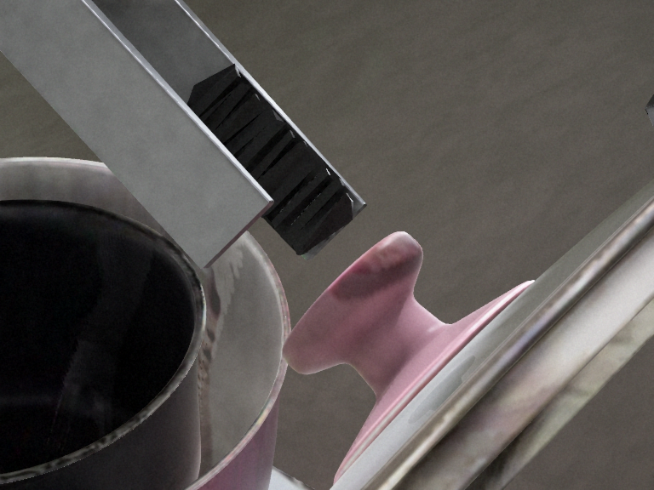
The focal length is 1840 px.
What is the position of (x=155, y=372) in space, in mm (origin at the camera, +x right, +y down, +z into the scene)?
(-81, 60, 868)

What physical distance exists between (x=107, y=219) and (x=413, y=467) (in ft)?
1.857

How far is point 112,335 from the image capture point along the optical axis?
87.6 centimetres

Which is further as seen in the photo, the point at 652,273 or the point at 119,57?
the point at 119,57

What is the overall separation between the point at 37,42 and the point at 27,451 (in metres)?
0.520

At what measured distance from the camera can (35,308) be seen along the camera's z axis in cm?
87.8

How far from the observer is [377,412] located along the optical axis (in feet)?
1.275

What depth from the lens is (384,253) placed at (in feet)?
1.307

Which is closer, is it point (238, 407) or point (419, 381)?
point (419, 381)

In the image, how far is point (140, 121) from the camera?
1.238ft

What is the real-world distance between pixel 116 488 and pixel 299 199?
322 mm

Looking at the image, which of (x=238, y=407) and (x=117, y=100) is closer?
(x=117, y=100)

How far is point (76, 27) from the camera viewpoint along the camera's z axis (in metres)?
0.379

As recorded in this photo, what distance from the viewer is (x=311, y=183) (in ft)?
1.481

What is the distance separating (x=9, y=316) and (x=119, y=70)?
520 mm

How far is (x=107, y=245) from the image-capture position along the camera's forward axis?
0.844 m

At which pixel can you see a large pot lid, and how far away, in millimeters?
[585,328], 286 millimeters

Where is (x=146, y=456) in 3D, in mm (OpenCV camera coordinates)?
(-74, 86, 750)
